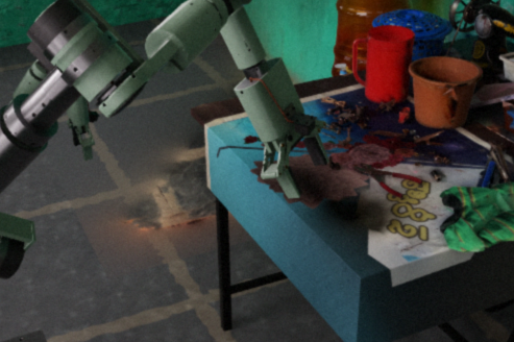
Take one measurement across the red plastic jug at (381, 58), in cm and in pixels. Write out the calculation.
Real size ≈ 21.9 cm
Edge pixels: (376, 103), (386, 25)
Size in pixels = √((386 − 376)² + (103 − 25)²) = 79 px
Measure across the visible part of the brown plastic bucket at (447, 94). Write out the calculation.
Real size ≈ 14.2 cm
Edge pixels: (414, 92), (473, 92)
Size in pixels = 473 − 414 = 59 px
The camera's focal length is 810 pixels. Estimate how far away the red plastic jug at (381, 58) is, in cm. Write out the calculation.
Depth = focal length × real size / size in pixels = 810 × 21.9 / 79 = 224.5 cm
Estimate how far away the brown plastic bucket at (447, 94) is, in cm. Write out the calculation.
Depth = focal length × real size / size in pixels = 810 × 14.2 / 59 = 194.9 cm
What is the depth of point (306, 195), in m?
1.859
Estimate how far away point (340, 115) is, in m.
2.175
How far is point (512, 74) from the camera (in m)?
2.277
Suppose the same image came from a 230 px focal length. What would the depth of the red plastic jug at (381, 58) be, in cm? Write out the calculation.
Depth = focal length × real size / size in pixels = 230 × 21.9 / 79 = 63.8 cm
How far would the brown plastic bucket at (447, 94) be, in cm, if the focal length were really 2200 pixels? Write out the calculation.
Depth = focal length × real size / size in pixels = 2200 × 14.2 / 59 = 529.5 cm
